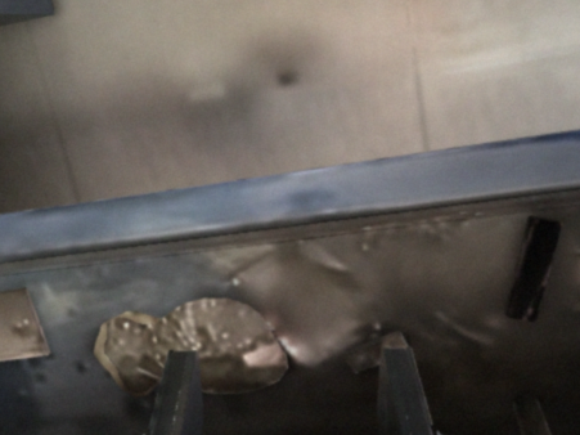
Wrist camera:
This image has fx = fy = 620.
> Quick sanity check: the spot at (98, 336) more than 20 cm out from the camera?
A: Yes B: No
A
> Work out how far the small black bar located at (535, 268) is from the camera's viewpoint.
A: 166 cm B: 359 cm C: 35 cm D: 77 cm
C
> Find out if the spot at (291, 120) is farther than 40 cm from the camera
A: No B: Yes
B
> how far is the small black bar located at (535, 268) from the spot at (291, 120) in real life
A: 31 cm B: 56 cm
B
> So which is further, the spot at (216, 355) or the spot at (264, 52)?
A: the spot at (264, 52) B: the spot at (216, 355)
A
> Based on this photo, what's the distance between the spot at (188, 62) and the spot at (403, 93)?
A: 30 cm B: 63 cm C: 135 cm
A
